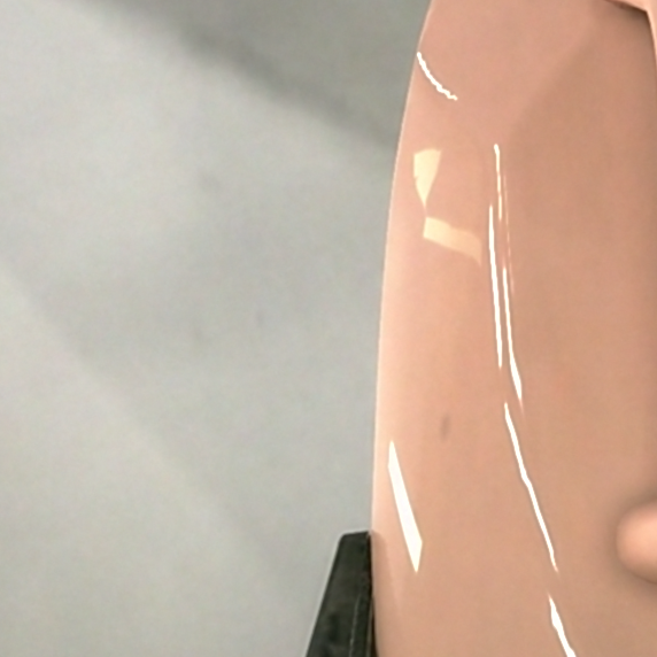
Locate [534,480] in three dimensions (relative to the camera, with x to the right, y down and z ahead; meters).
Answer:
(0.021, 0.016, 0.078)

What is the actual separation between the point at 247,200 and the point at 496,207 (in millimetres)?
507

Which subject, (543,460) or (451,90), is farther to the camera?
(451,90)

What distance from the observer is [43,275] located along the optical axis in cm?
62.2

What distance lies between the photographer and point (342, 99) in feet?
1.87

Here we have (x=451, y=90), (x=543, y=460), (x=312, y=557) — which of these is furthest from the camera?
(x=312, y=557)

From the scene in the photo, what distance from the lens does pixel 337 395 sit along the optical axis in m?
0.57

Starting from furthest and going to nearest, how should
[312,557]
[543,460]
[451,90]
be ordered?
[312,557], [451,90], [543,460]

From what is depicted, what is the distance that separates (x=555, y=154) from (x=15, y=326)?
0.60m

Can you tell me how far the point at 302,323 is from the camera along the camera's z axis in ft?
1.88

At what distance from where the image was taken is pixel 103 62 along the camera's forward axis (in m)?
0.61

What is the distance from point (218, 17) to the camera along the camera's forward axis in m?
0.59

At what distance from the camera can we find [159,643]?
1.954ft

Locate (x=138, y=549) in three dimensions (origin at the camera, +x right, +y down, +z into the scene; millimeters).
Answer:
(-144, 170, 601)

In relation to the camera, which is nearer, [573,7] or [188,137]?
[573,7]

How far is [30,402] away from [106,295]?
0.10 m

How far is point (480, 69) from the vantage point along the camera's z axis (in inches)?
4.06

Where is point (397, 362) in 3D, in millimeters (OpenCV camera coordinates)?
(10, 5, 109)

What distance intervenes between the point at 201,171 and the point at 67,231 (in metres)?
0.11

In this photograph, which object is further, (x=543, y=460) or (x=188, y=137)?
(x=188, y=137)

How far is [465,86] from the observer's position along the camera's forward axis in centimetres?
10.4

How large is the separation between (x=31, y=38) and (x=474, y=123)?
0.61 m

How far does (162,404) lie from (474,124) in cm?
52.6
